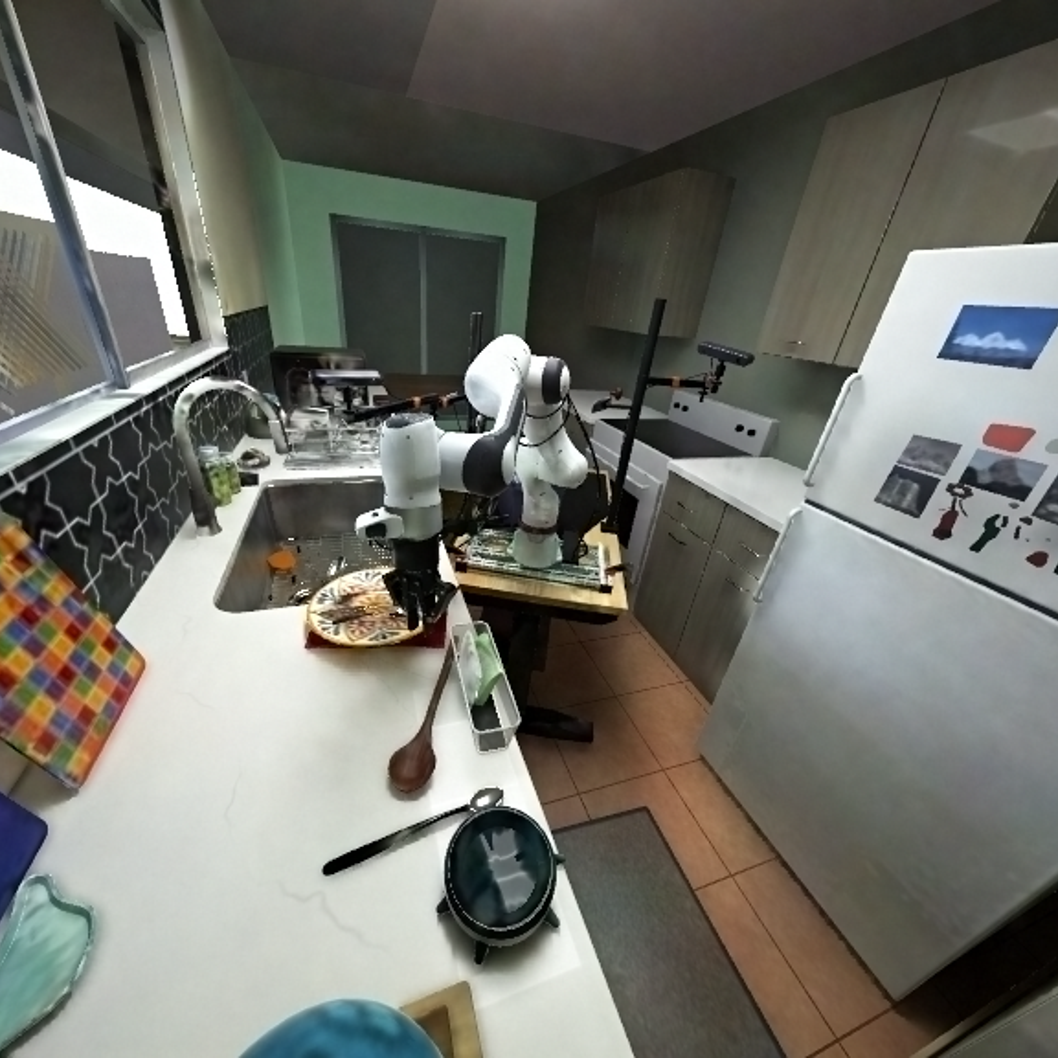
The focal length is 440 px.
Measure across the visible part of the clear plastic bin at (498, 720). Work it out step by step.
Physical size ~ 23.2 cm
Edge pixels: (472, 622), (502, 751)
Apparent size = sqrt((502 - 472)**2 + (751 - 622)**2) = 132 px
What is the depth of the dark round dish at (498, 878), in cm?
45.8
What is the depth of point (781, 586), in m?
1.293
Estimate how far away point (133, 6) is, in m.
1.198
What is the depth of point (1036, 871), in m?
0.836
